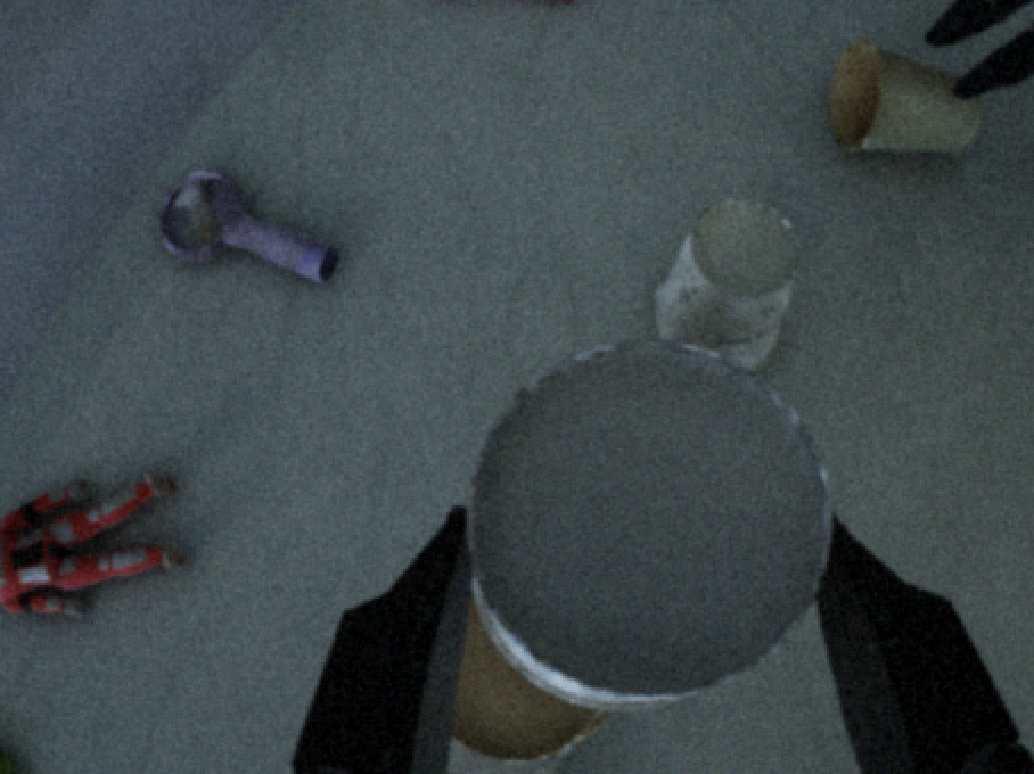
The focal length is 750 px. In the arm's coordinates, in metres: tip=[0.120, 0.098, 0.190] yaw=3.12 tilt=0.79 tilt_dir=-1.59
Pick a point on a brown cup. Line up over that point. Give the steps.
Brown cup: at (862, 83)
Where the gripper would land: (608, 574)
Error right in the image ≈ 0.177 m
Error up in the image ≈ 0.313 m
Image right, in the arm's axes = (cos(yaw), sin(yaw)) = (cos(3.12), sin(3.12)) = (-1.000, 0.022)
Image up, in the arm's axes = (-sin(yaw), cos(yaw)) = (-0.022, -1.000)
Move = error right × image right + error up × image up = 0.177 × (-1.000, 0.022) + 0.313 × (-0.022, -1.000) = (-0.184, -0.309) m
New position = tip + move = (0.120, 0.098) + (-0.184, -0.309) = (-0.064, -0.211) m
Distance to move = √((-0.184)² + (-0.309)²) = 0.360 m
Lined up before the move (within 0.02 m)? 0.360 ≥ 0.02, so no
